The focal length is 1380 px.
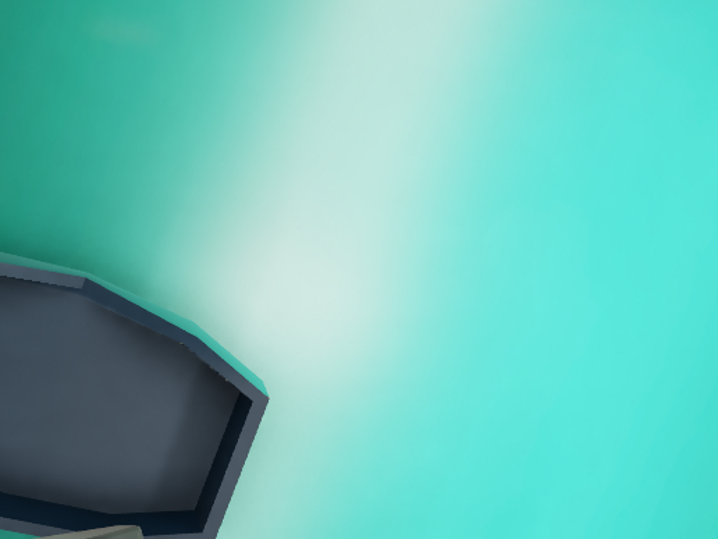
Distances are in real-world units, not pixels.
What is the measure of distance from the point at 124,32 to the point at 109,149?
0.61 inches

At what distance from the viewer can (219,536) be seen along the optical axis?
0.642ft

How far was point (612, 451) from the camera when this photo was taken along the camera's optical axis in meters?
0.203

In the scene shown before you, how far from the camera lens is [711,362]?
0.204 meters

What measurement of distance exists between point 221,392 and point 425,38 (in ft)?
0.184

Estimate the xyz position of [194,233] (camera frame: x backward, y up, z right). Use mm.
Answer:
(-189, 5, -22)

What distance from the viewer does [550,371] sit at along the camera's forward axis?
200 mm

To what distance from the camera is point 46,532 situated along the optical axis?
0.550 feet

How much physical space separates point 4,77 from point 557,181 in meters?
0.076

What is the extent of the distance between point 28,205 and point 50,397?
2.8 centimetres

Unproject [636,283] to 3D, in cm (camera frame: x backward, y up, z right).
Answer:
(-20.0, -0.2, 4.1)

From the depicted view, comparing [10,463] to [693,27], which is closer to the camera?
[10,463]

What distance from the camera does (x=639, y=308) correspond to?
20.1cm

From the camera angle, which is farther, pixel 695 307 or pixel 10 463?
pixel 695 307

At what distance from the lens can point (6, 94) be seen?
0.182 metres

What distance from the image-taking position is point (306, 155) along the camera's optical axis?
0.190 metres
